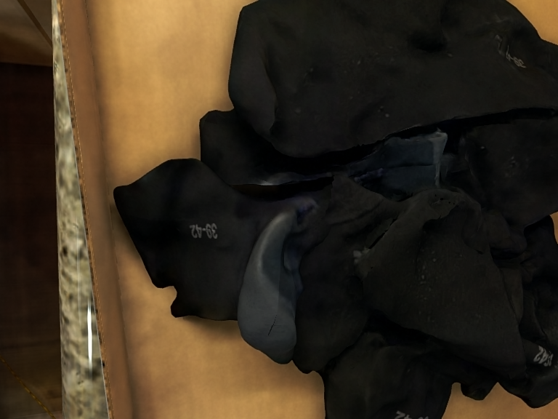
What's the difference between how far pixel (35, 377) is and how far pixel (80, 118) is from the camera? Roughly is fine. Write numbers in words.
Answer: Eighty-six centimetres.
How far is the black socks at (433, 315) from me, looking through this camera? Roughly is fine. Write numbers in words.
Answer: Twenty-three centimetres.
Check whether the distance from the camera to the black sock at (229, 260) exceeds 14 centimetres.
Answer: Yes.
